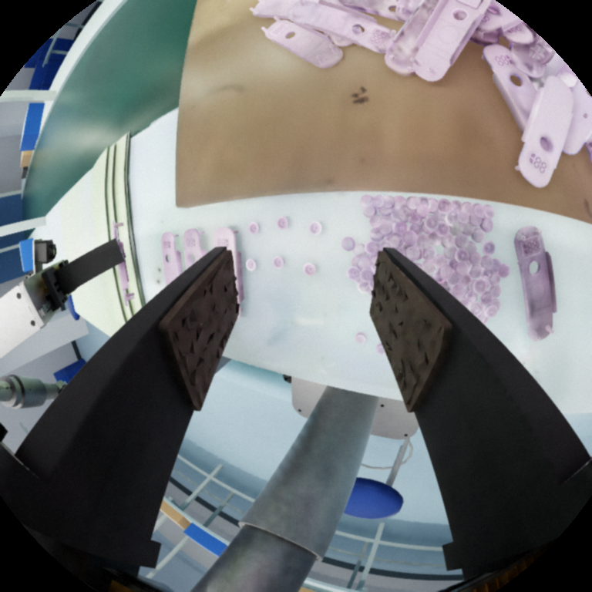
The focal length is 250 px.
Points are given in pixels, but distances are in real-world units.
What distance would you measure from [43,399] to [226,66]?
61.2 cm

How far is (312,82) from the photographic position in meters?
0.150

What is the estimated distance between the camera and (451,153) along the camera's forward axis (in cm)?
12.9

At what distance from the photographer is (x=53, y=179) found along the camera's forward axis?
0.562 metres

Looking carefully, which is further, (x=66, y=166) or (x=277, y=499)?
(x=66, y=166)

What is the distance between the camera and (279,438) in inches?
57.70

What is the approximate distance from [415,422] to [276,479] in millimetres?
578

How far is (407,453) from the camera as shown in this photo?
1078 millimetres

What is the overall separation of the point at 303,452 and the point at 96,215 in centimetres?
59.0

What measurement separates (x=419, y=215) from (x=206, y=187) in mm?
201

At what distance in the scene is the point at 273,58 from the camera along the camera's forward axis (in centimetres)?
15.3

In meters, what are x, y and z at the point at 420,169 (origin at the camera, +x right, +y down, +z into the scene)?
(0.088, -0.090, 0.143)

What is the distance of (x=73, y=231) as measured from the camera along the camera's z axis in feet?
1.391

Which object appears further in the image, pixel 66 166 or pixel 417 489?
pixel 417 489

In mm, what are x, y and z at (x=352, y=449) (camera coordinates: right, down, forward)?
(111, 301, 409)

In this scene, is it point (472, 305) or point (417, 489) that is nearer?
point (472, 305)

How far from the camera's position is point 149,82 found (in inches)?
9.46
